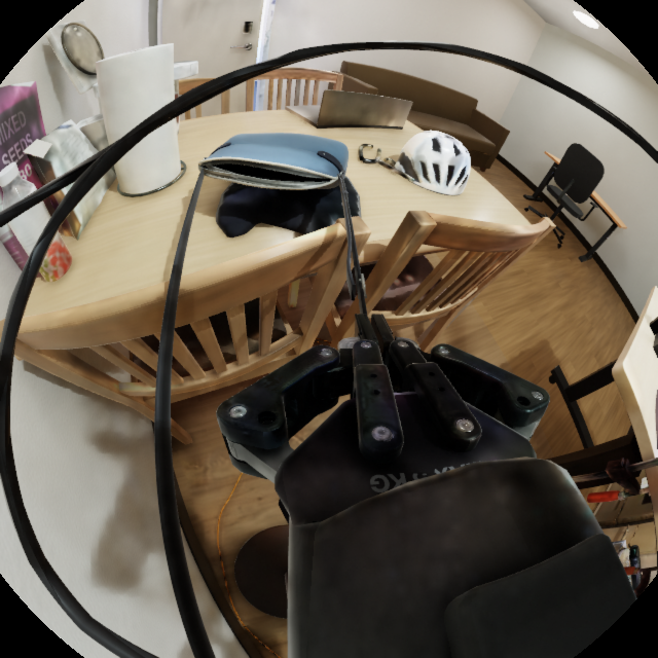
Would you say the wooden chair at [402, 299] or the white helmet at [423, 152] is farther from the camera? The wooden chair is farther.
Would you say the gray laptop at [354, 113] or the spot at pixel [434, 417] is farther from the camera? The gray laptop at [354, 113] is farther.
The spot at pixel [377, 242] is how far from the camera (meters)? Roughly 0.461 m.
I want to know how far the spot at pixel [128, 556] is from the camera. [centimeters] The spot at pixel [128, 556] sits about 32.9 cm away.
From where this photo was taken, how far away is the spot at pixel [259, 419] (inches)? Roughly 3.3 in from the viewpoint.
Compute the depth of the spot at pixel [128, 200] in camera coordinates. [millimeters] I'd estimate 425 mm.
